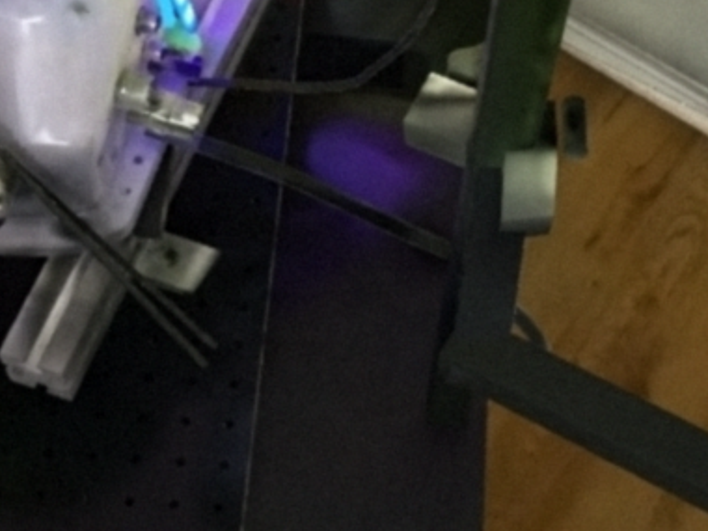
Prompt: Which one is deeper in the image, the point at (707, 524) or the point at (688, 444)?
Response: point at (707, 524)

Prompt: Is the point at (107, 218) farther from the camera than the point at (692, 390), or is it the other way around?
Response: point at (692, 390)

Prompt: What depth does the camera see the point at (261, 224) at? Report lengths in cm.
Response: 94.8

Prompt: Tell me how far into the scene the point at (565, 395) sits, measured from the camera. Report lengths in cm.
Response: 59.2

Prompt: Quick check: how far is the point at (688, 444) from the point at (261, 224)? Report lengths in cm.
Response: 42.5

